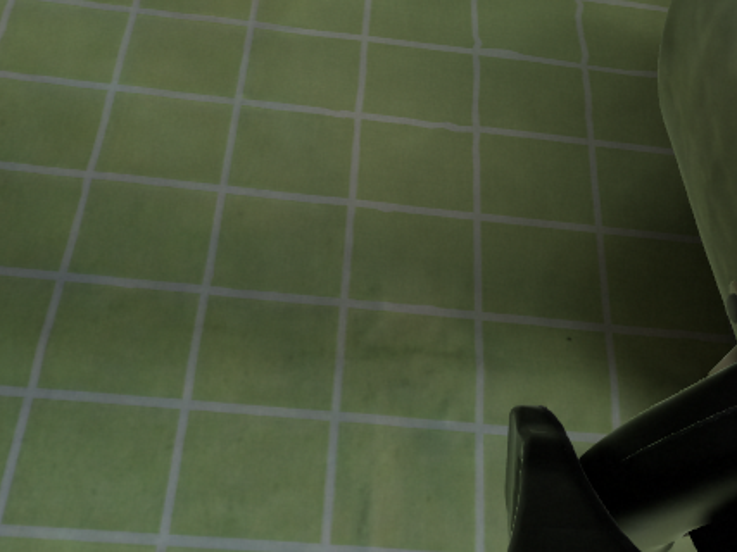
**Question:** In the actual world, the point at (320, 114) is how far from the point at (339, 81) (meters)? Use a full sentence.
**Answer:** The direct distance between the point at (320, 114) and the point at (339, 81) works out to 0.018 m.

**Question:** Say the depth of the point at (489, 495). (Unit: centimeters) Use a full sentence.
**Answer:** From where the picture was taken, the point at (489, 495) is about 20.1 cm away.

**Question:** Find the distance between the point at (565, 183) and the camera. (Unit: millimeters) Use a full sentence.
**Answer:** Relative to the camera, the point at (565, 183) sits at a depth of 250 mm.

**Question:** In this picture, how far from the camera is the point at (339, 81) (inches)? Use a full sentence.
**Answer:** The estimated depth of the point at (339, 81) from the camera is 10.2 in.

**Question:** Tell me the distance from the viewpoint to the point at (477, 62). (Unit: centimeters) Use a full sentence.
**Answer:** The point at (477, 62) is at a depth of 26.9 cm.

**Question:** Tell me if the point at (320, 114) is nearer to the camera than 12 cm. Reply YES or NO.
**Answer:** NO

